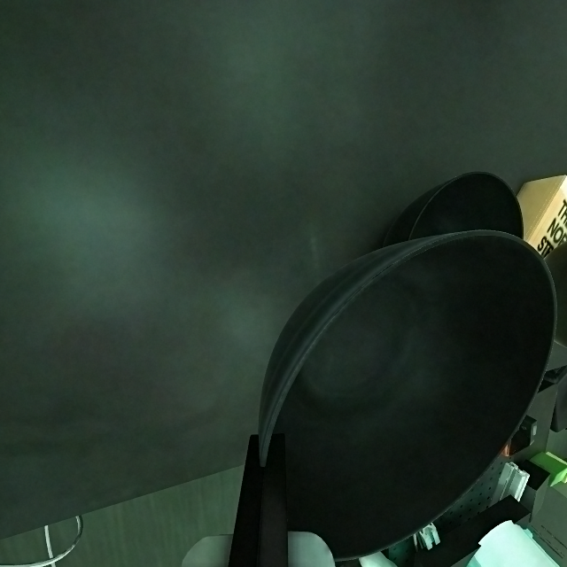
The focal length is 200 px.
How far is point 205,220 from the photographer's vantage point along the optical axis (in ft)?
0.632

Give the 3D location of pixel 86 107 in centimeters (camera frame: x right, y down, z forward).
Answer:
(-15.2, -13.5, 15.5)

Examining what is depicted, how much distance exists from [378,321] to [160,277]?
196 millimetres

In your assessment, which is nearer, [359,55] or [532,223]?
[359,55]

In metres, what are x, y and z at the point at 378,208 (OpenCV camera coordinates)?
(0.115, -0.090, 0.243)

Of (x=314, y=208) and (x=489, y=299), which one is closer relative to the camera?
(x=489, y=299)

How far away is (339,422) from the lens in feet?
0.508

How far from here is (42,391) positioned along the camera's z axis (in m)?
0.183

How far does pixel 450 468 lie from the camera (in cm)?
13.5

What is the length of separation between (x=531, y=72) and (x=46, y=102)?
0.537 metres

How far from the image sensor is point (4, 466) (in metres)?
0.186

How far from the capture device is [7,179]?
0.150 m

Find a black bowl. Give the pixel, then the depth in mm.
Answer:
[393,440], 153 mm

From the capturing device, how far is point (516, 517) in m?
0.344

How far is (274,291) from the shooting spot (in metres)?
0.226

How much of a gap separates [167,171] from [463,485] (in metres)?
0.317

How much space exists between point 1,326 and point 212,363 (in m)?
0.172

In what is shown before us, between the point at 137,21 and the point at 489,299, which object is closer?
the point at 489,299
